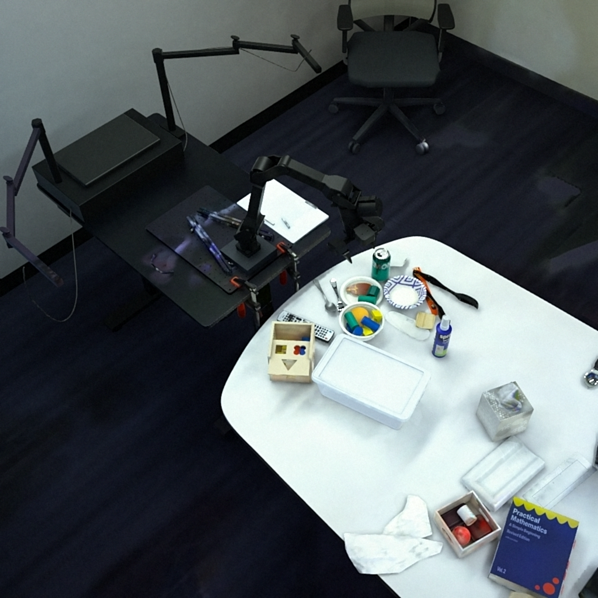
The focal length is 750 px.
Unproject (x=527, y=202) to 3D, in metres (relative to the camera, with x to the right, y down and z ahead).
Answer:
(1.225, -0.515, 4.004)

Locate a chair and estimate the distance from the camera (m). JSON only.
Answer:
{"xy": [369, 61], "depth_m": 4.000}

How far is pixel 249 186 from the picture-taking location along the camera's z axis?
9.292 feet

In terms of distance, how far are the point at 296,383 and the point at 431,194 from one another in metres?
1.971

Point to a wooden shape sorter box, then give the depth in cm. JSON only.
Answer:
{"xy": [290, 371], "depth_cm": 231.9}

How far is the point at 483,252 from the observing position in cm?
378.9

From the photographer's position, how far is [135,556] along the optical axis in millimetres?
2859

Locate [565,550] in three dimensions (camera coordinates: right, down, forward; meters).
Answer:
(0.723, 0.682, 2.028)

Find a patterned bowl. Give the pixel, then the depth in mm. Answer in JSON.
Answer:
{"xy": [403, 286], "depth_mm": 2683}

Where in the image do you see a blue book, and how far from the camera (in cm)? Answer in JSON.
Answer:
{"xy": [528, 542], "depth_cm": 204.8}

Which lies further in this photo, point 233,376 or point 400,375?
point 233,376

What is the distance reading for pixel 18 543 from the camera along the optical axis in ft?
9.527

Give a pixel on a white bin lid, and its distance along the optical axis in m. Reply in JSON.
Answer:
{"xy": [377, 383], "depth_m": 2.301}

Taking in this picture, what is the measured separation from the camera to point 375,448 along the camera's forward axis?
2291 mm

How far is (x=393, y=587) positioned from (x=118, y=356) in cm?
186.5

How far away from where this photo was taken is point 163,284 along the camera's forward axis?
2.546m

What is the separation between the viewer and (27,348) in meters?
3.492

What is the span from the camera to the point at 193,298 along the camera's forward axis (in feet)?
8.204

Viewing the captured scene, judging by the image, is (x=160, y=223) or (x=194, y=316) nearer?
(x=194, y=316)

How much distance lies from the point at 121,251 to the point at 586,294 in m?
2.232

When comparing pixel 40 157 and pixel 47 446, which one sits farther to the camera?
pixel 40 157

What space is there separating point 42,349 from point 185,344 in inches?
26.31
